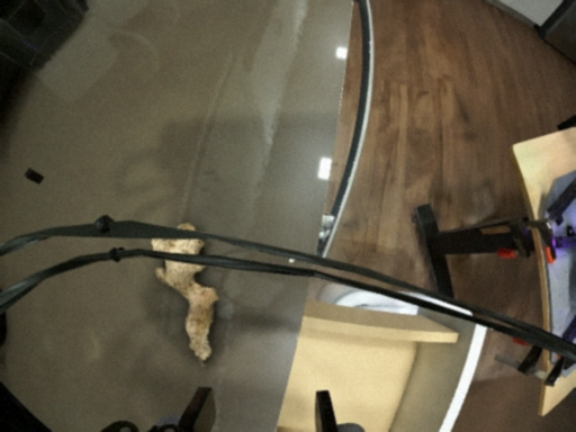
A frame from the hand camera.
nearest to cam (the surface at (132, 199)|the tan ginger root @ (199, 316))	The tan ginger root @ (199, 316)
estimated depth of the surface at (433, 187)	111.7 cm
the surface at (492, 285) z distance from camera	103.0 cm
farther from camera (the surface at (197, 394) vs the surface at (53, 305))	The surface at (53, 305)
